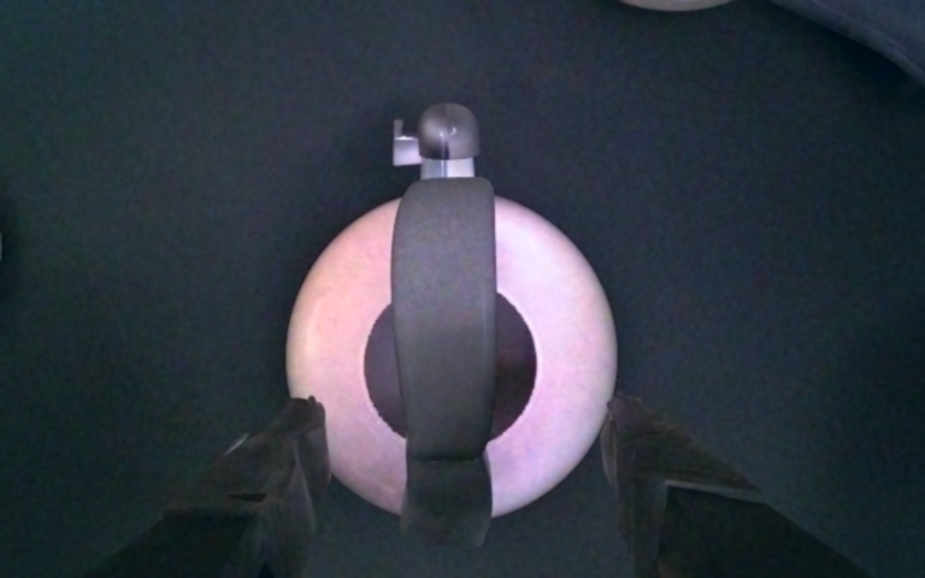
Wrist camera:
Q: Which of the toy kettle @ (507, 329) and the spot at (345, 308) is closer to the fingertips of the robot arm?
A: It would be the spot at (345, 308).
Q: Forward distance along the gripper's pointing direction, fingertips to the spot at (885, 17) (cm)?
A: It's 17.5 centimetres.
Q: how far is the spot at (885, 17) off the gripper centerline, left or right (cm)?
A: About 14.9 centimetres right, I think.
Q: In this image, is the spot at (915, 352) less than 10 centimetres from the tips of the fingers? (yes/no)
A: no
